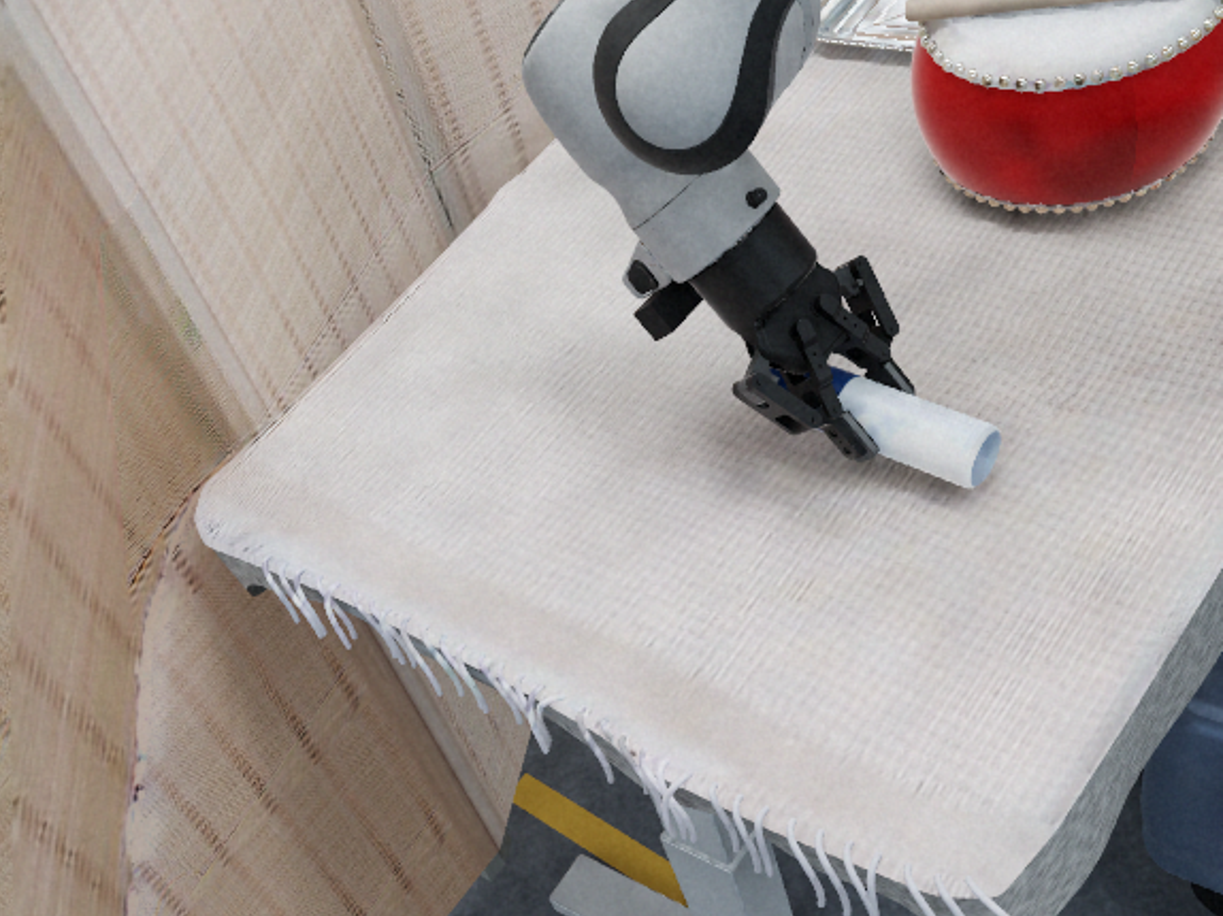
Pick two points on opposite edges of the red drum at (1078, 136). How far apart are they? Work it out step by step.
Physical span ≈ 14.3 cm
Edges: (1062, 6), (1087, 208)
Span in the image = √((1087 − 1062)² + (208 − 6)²) = 204 px
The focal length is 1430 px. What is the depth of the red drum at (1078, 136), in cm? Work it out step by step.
Depth = focal length × physical span ÷ span in the image = 1430 × 14.3 ÷ 204 = 100.2 cm
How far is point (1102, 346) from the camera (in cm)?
100.4
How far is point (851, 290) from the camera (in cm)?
96.8
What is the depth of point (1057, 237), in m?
1.082
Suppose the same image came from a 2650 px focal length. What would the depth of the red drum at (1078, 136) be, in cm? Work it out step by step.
Depth = focal length × physical span ÷ span in the image = 2650 × 14.3 ÷ 204 = 185.8 cm
